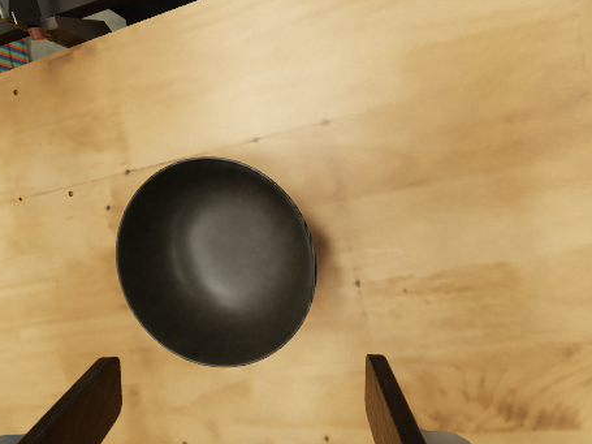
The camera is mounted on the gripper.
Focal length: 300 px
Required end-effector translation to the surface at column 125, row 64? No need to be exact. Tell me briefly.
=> Shift 16cm left, 17cm up and 21cm forward.
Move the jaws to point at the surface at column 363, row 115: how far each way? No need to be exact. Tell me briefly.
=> Go 8cm right and 11cm up.
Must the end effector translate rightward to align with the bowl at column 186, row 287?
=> No
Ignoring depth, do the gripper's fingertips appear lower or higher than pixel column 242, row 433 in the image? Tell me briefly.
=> In the image, the gripper's fingertips appear higher than pixel column 242, row 433.
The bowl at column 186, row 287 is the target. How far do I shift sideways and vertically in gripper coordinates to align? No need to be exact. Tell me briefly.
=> Move the gripper 9cm left and 5cm down.
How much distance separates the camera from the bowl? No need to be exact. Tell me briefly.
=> About 30cm.
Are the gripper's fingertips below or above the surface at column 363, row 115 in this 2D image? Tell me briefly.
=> In the 2D image, the gripper's fingertips are below the surface at column 363, row 115.
